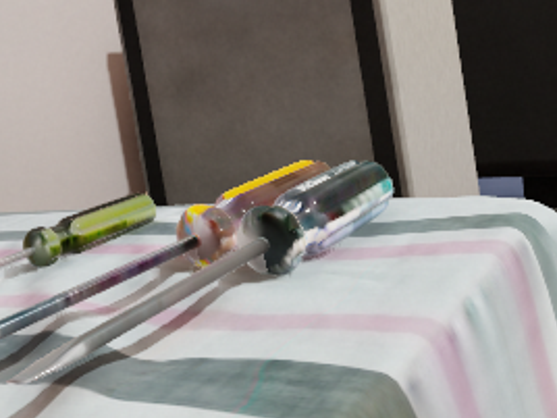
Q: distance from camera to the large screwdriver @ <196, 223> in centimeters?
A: approx. 26.8 centimeters
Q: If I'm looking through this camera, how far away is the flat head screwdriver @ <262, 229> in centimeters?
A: approx. 25.1 centimeters
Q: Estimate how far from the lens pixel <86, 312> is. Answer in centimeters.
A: approx. 23.8 centimeters
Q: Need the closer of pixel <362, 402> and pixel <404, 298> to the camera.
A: pixel <362, 402>
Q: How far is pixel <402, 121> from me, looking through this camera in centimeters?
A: approx. 55.9 centimeters
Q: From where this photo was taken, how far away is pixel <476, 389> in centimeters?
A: approx. 20.8 centimeters
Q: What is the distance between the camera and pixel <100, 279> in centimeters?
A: approx. 23.1 centimeters
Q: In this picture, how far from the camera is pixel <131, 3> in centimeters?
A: approx. 62.8 centimeters
